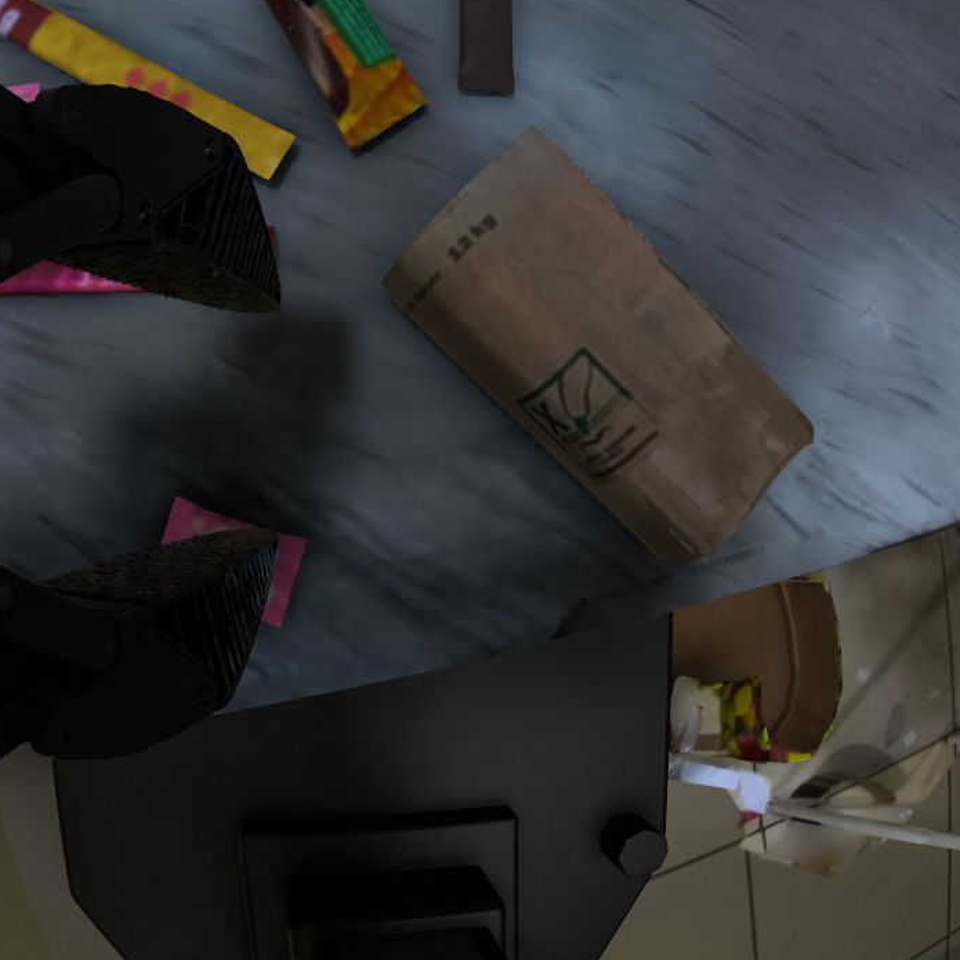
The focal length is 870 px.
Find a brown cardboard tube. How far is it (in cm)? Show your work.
Position in the image: (622, 339)
Endpoints: (451, 199), (756, 504)
Span in the image = √((756 − 451)² + (504 − 199)²) = 431 px
Actual span ≈ 13.8 cm
Distance = focal length × actual span ÷ span in the image = 870 × 13.8 ÷ 431 = 27.9 cm
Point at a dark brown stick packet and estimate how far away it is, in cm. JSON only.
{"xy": [485, 64], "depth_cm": 30.3}
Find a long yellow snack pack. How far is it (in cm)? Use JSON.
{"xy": [31, 24], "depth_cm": 24.4}
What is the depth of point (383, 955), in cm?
57.0
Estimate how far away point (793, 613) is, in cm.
117.1
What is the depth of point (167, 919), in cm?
64.1
